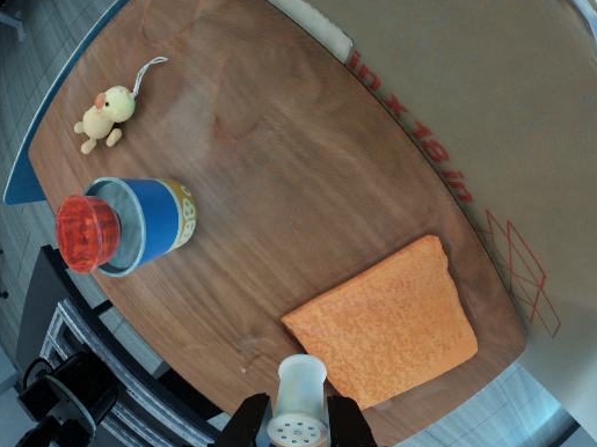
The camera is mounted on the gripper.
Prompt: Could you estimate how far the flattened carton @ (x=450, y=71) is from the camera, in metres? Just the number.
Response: 0.100

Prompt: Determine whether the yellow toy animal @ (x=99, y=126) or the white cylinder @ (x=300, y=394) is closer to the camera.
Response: white cylinder

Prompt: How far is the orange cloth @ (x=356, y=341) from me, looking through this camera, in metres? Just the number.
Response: 0.213

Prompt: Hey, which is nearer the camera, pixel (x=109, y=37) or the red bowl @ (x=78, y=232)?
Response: red bowl @ (x=78, y=232)

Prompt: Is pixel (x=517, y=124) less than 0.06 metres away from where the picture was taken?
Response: No

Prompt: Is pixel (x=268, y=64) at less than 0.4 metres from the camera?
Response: Yes

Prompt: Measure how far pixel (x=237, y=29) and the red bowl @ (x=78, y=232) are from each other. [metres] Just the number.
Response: 0.208

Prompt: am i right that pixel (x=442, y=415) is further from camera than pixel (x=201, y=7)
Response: Yes

